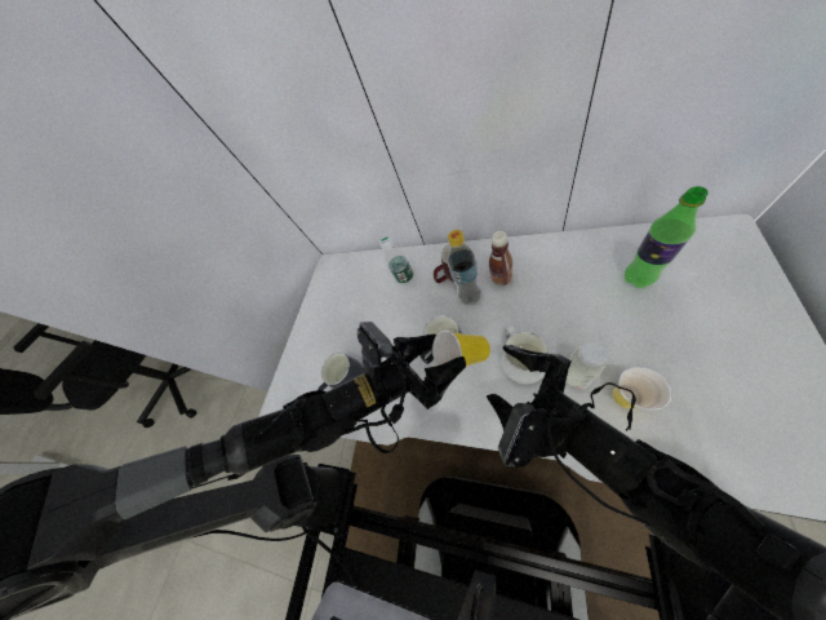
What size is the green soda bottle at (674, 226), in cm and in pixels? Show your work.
Actual span ≈ 22.1 cm
Edges: (629, 284), (705, 188)
Span in the image = √((705 − 629)² + (284 − 188)²) = 122 px
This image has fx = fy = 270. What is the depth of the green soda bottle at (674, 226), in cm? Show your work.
Distance from the camera = focal length × actual span / span in the image = 270 × 22.1 / 122 = 48.9 cm
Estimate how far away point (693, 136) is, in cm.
50.5
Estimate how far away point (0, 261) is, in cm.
41.7
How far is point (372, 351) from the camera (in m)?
0.36
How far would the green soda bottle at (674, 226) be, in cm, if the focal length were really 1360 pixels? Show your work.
Distance from the camera = focal length × actual span / span in the image = 1360 × 22.1 / 122 = 246.4 cm
